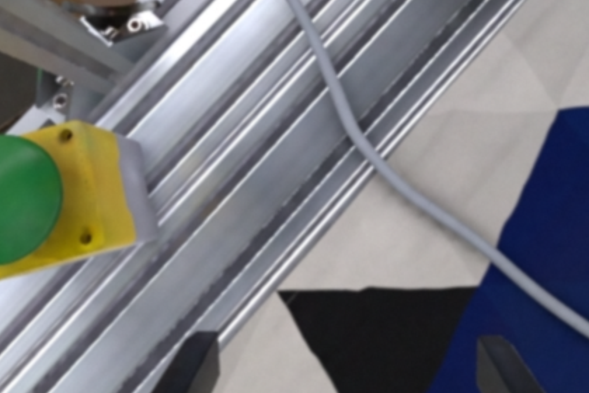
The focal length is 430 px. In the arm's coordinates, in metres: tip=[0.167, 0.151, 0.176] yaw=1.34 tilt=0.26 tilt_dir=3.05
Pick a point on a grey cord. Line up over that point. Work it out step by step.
Grey cord: pixel (324, 65)
Where the gripper would land: (345, 279)
Offset right in the picture ~ -0.011 m
Offset up in the picture ~ 0.132 m
Picture right, in the arm's axes = (cos(yaw), sin(yaw)) = (cos(1.34), sin(1.34)) = (0.229, 0.973)
Picture up, in the arm's axes = (-sin(yaw), cos(yaw)) = (-0.973, 0.229)
Move = offset right * picture right + offset up * picture up = -0.011 * (0.229, 0.973) + 0.132 * (-0.973, 0.229) = (-0.131, 0.020) m
Target = tip + move = (0.167, 0.151) + (-0.131, 0.020) = (0.036, 0.171) m
Distance to move = sqrt((-0.131)**2 + 0.020**2) = 0.133 m
Already lined up (within 0.02 m)? 0.133 >= 0.02, so no
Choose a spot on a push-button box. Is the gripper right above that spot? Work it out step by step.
Push-button box: pixel (48, 208)
Where the gripper would land: (345, 279)
Offset right in the picture ~ -0.135 m
Offset up in the picture ~ 0.045 m
Picture right, in the arm's axes = (cos(yaw), sin(yaw)) = (cos(1.34), sin(1.34)) = (0.229, 0.973)
Picture up, in the arm's axes = (-sin(yaw), cos(yaw)) = (-0.973, 0.229)
Move = offset right * picture right + offset up * picture up = -0.135 * (0.229, 0.973) + 0.045 * (-0.973, 0.229) = (-0.075, -0.121) m
Target = tip + move = (0.167, 0.151) + (-0.075, -0.121) = (0.092, 0.030) m
Distance to move = sqrt((-0.075)**2 + (-0.121)**2) = 0.142 m
Lined up (within 0.02 m)? 0.142 >= 0.02, so no
